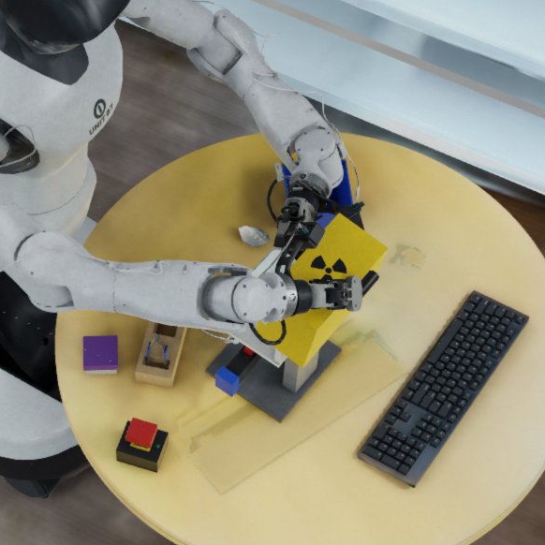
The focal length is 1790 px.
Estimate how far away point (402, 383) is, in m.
3.425
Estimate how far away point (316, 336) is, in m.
3.049
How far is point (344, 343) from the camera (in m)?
3.469
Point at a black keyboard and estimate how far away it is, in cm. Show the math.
Location: (442, 394)
Edge pixels: (416, 369), (470, 406)
Apparent size = sqrt((470 - 416)^2 + (406 - 369)^2) = 65 px
True size ≈ 12.9 cm
Distance from the camera = focal length * true size / apparent size = 1790 * 12.9 / 65 = 355.2 cm
